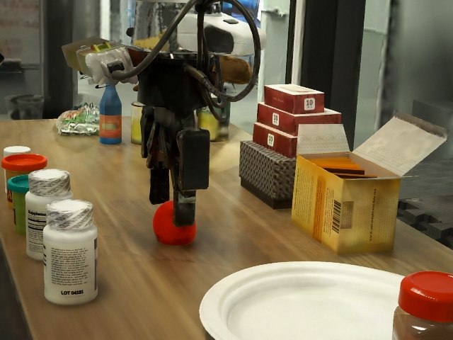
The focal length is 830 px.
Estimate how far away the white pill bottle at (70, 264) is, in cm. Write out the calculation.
True size ≈ 6.5 cm
Edge pixels: (70, 230), (71, 305)
Size in the image = √((71 − 70)² + (305 − 230)²) = 75 px
Distance = focal length × true size ÷ size in the image = 830 × 6.5 ÷ 75 = 71.9 cm
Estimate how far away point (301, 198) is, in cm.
92.0
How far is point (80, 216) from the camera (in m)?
0.691
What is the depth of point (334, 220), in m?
0.852
